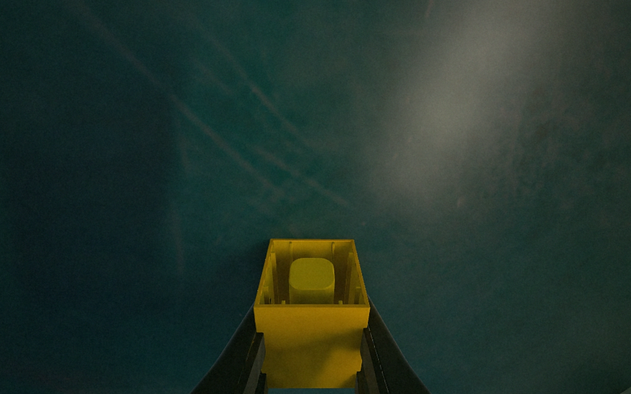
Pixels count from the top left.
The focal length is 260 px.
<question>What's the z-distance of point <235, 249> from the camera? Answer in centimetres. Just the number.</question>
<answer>10.1</answer>
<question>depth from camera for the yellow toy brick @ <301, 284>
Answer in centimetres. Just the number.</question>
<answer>8.0</answer>
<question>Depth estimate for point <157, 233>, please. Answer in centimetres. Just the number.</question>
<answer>9.7</answer>
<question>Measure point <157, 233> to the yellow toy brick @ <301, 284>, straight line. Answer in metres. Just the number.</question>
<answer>0.059</answer>
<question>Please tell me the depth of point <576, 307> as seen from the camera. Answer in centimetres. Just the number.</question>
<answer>11.9</answer>
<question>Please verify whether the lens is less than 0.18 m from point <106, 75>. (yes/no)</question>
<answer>Yes.</answer>
